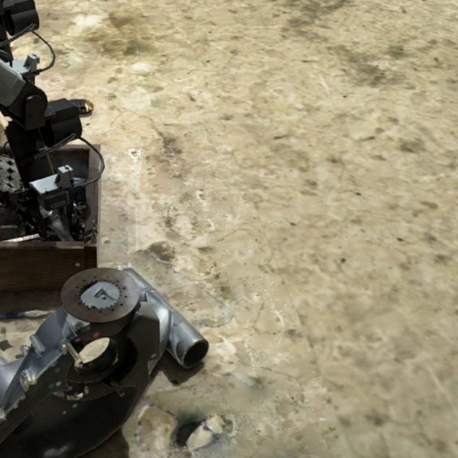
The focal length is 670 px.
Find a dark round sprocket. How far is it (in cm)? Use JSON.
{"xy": [79, 278], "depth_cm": 85.1}
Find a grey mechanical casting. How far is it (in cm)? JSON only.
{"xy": [63, 413], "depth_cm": 94.1}
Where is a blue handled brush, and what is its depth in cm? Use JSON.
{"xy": [17, 316], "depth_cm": 112.4}
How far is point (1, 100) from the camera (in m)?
1.022
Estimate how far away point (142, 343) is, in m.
0.864
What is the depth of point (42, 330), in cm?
83.0
